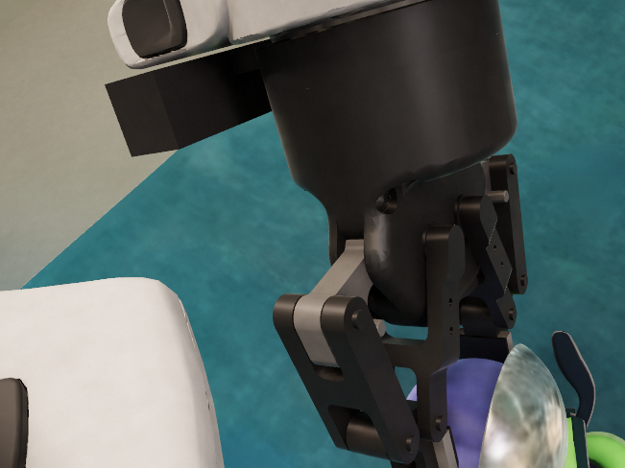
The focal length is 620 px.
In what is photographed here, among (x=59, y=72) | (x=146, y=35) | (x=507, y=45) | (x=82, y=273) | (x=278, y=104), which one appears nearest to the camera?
(x=278, y=104)

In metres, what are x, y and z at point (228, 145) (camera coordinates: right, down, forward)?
(-0.076, -0.080, 0.558)

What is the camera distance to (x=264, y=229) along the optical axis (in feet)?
1.635

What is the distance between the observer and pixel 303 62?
16.7 cm

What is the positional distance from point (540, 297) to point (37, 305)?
0.374 metres

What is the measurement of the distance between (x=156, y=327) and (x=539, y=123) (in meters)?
0.465

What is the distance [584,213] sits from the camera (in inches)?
17.93

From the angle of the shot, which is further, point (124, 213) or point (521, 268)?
point (124, 213)

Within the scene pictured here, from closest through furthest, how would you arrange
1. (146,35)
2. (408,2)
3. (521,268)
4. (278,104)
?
(408,2), (278,104), (146,35), (521,268)

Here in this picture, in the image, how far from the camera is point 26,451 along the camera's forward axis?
0.316 ft

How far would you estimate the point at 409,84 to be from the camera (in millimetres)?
161

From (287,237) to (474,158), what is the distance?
0.326 metres

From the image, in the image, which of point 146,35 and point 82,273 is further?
point 82,273

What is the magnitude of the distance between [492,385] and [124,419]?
0.154 metres

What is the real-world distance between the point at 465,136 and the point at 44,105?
183.2cm

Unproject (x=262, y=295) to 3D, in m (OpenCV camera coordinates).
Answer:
(-0.037, 0.047, 0.464)

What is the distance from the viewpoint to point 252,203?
515mm

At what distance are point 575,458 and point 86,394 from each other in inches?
11.21

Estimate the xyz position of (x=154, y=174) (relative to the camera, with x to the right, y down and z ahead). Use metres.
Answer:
(-0.141, -0.053, 0.554)

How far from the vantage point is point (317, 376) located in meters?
0.174

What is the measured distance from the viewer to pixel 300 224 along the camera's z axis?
19.48 inches

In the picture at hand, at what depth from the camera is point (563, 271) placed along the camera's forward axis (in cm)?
43.2

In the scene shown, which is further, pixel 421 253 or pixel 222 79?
pixel 222 79
